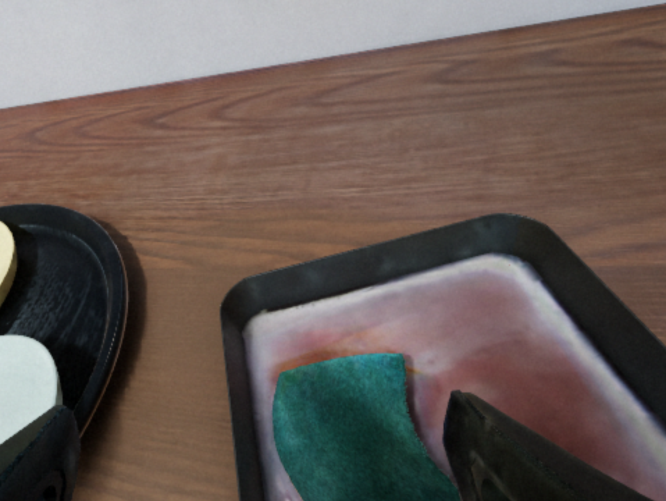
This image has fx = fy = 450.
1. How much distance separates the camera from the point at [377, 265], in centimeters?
28.8 cm
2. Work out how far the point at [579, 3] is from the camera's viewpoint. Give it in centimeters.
54.0 cm
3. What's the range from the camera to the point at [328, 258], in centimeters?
27.7 cm
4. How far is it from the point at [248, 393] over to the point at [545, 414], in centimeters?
14.1 cm
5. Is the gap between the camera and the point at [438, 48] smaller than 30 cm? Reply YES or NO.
NO
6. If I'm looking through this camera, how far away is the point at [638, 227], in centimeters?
33.5 cm
